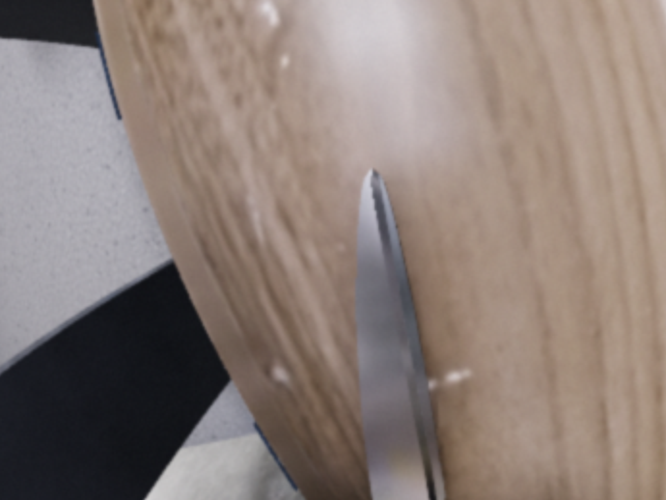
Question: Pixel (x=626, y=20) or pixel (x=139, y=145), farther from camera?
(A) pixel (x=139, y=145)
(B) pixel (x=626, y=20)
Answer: (A) pixel (x=139, y=145)

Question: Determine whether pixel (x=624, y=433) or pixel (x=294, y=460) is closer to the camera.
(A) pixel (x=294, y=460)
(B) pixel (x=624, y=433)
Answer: (B) pixel (x=624, y=433)

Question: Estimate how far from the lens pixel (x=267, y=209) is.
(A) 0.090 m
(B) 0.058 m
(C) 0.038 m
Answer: (A) 0.090 m

